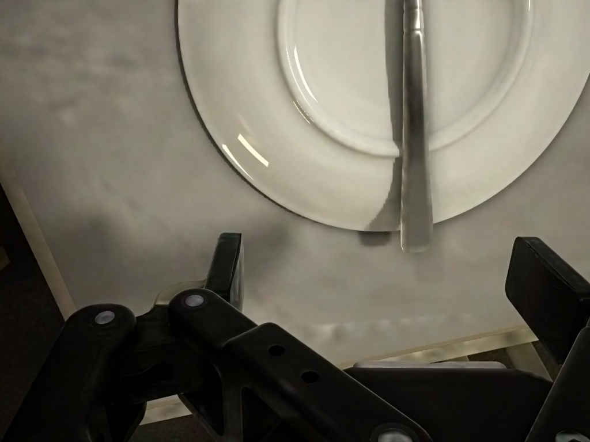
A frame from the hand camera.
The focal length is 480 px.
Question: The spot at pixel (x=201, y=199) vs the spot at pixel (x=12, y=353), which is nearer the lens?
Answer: The spot at pixel (x=201, y=199) is nearer the lens.

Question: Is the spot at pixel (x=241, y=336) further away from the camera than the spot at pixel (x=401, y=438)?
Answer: yep

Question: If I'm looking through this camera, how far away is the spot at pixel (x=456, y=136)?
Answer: Somewhere near 216 mm.

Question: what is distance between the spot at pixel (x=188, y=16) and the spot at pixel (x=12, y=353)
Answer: My estimate is 1206 mm.

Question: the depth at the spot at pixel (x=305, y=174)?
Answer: The camera is 228 mm from the spot at pixel (x=305, y=174).

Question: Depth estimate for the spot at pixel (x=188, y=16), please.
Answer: The depth is 214 mm.

